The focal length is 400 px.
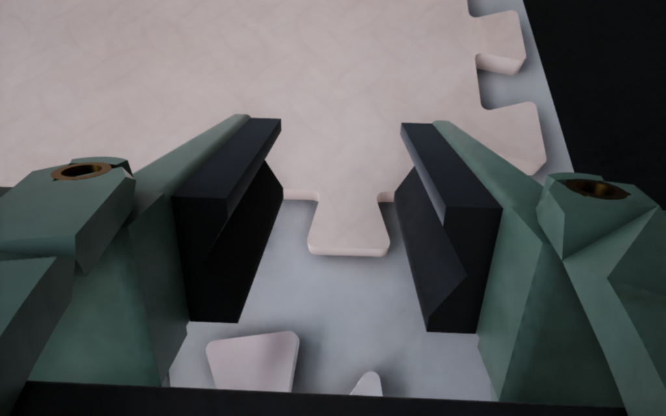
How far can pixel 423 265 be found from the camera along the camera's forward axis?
0.071 m

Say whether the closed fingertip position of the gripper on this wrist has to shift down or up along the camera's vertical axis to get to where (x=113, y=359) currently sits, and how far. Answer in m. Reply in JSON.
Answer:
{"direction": "down", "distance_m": 0.030}

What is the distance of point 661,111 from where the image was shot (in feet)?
1.166

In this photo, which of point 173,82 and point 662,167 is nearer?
point 173,82

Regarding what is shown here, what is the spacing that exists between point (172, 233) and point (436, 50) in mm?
141

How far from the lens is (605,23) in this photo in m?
0.397

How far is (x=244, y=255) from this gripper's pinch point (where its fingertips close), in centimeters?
4.1

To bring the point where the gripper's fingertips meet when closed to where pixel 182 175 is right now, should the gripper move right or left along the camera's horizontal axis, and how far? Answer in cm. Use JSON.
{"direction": "left", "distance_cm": 2.4}

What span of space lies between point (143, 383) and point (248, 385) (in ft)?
0.224

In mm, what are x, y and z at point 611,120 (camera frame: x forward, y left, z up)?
(352, -242, 76)

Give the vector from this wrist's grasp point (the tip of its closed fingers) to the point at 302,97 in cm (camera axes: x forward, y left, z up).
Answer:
(5.2, 1.3, 3.1)

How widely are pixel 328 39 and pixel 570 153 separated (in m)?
0.267

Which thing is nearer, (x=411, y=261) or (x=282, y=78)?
(x=411, y=261)

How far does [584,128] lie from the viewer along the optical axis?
13.75 inches

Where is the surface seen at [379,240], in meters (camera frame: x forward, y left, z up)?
(0.131, -0.015, -0.011)

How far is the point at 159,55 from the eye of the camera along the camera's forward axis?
163 millimetres

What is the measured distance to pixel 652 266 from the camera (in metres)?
0.031

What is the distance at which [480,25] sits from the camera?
6.59 inches

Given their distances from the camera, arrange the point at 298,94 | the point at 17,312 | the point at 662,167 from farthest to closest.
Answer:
the point at 662,167 → the point at 298,94 → the point at 17,312

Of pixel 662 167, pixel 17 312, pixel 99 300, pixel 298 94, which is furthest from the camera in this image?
pixel 662 167

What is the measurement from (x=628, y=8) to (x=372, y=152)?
42.4 centimetres

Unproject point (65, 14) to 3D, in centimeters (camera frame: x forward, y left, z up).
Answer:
(17.2, 11.4, 8.3)

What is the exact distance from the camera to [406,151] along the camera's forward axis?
14.4cm

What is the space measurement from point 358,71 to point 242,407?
0.495 feet

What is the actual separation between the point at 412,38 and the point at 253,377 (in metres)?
0.139

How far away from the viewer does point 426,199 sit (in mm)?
85
